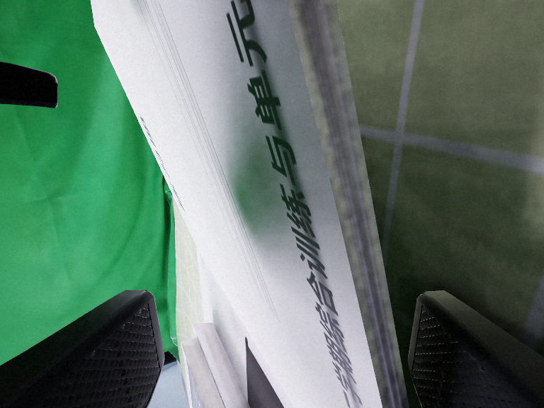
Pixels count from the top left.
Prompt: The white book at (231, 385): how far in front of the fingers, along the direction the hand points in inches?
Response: 5.1 inches

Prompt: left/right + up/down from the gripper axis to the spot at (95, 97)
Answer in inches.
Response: 9.7 inches left, then 1.6 inches up

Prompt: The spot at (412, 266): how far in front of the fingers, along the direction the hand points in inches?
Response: 0.5 inches

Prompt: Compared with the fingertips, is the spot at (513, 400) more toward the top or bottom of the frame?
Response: bottom

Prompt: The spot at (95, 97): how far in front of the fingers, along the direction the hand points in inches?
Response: 14.6 inches

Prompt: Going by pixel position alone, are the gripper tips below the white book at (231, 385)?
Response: no

